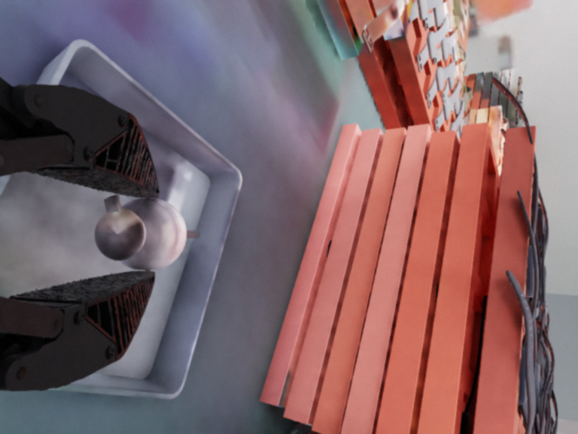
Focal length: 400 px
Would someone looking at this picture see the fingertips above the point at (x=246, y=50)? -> no
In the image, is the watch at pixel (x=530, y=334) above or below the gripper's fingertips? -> below
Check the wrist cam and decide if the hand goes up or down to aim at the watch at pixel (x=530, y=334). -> down
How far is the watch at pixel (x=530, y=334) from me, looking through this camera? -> 28.9 cm
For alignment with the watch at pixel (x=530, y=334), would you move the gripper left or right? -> right
